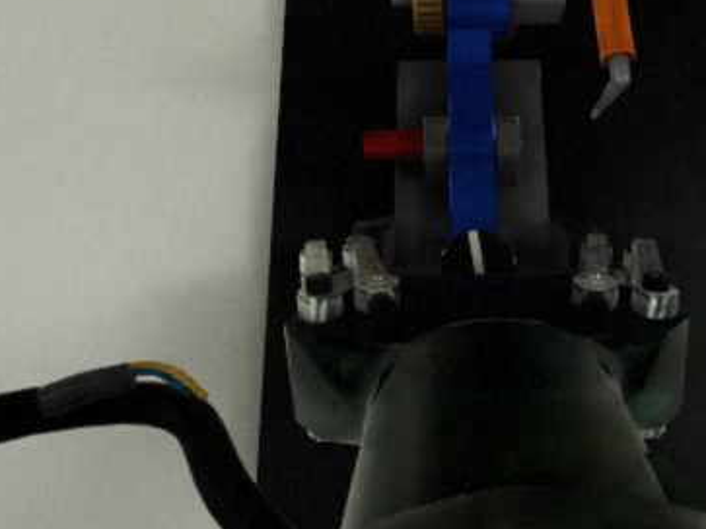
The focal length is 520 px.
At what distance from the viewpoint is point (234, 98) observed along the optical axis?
0.972 feet

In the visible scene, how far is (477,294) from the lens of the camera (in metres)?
0.130

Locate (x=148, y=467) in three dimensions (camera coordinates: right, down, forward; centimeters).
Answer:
(-8.6, 8.7, 27.3)

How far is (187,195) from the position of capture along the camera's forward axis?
0.957 ft

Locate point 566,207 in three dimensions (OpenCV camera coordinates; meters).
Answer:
(0.101, -0.027, 0.230)

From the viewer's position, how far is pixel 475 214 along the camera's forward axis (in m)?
0.191

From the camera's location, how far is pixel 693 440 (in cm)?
20.6

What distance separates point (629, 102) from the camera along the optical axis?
23.1 centimetres

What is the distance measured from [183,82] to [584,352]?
0.916 ft

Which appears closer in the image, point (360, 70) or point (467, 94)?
point (467, 94)

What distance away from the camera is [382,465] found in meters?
0.074

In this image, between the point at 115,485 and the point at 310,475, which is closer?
the point at 310,475

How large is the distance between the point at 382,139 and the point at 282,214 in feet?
0.236

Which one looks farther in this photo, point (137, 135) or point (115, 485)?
point (137, 135)

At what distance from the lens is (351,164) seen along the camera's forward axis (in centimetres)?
25.4

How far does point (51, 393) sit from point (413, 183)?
0.535ft

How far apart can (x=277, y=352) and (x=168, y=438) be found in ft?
0.225
